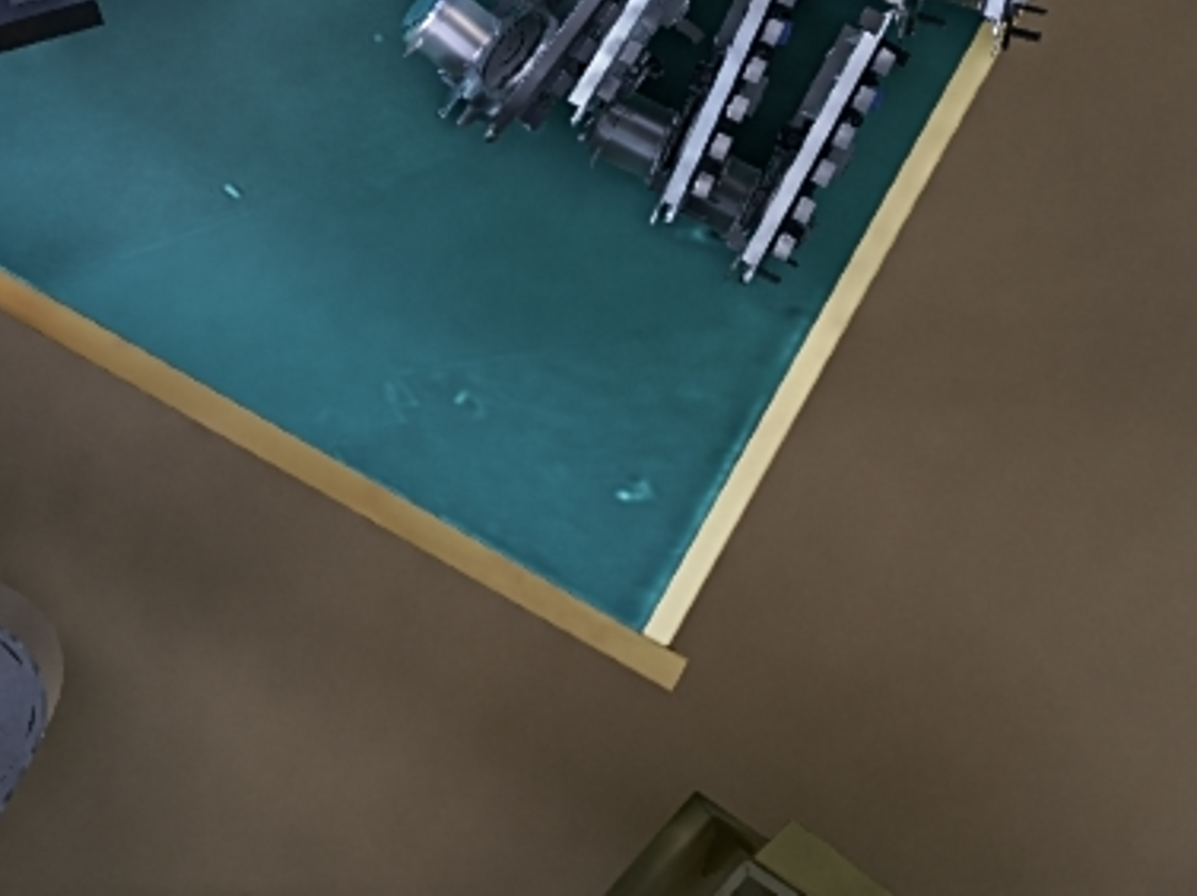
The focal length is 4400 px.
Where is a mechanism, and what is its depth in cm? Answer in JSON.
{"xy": [817, 131], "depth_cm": 176.5}
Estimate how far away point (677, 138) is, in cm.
176.6
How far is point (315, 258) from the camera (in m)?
1.835
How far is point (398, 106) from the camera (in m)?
1.842
